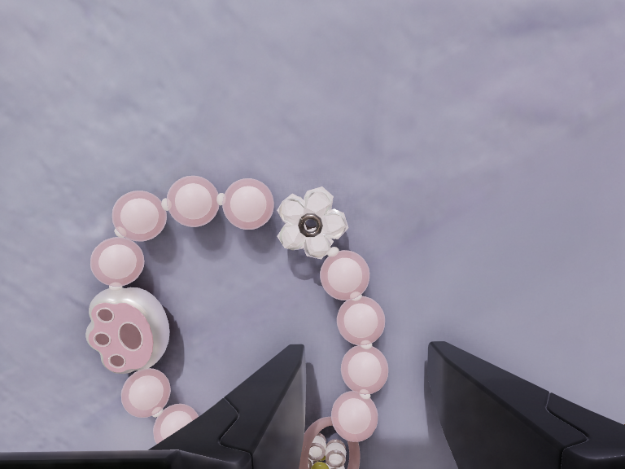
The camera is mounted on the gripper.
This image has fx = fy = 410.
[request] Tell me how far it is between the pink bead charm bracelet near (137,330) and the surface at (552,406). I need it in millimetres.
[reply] Approximately 91 millimetres.
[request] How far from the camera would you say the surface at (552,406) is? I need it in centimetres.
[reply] That's 6.6 centimetres.
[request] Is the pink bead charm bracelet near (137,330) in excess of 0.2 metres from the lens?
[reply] no
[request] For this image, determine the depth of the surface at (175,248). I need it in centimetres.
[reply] That's 11.1 centimetres.
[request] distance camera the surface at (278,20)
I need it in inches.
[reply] Around 3.9 inches.
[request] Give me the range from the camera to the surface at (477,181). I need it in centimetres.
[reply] 10.6 centimetres or so.
